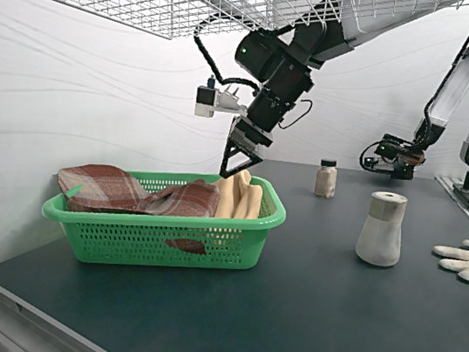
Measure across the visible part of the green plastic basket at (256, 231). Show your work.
True size ≈ 32.6 cm
Edge pixels: (68, 238), (284, 218)
Size in pixels = √((284 - 68)² + (238 - 218)²) = 217 px
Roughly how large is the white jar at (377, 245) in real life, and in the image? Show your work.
True size ≈ 7.5 cm
Edge pixels: (374, 264), (383, 221)
Size in pixels = √((383 - 374)² + (264 - 221)²) = 44 px
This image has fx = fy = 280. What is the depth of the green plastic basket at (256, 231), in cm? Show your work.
Distance from the camera = focal length × true size / size in pixels = 280 × 32.6 / 217 = 42.1 cm
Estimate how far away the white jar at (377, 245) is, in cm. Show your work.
Distance from the camera = focal length × true size / size in pixels = 280 × 7.5 / 44 = 47.7 cm
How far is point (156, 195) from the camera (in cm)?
52.5
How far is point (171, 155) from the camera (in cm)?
81.3
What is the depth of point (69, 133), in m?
0.530
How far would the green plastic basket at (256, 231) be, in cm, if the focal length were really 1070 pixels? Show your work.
Distance from the camera = focal length × true size / size in pixels = 1070 × 32.6 / 217 = 160.7 cm
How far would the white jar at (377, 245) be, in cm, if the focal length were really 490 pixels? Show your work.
Distance from the camera = focal length × true size / size in pixels = 490 × 7.5 / 44 = 83.5 cm
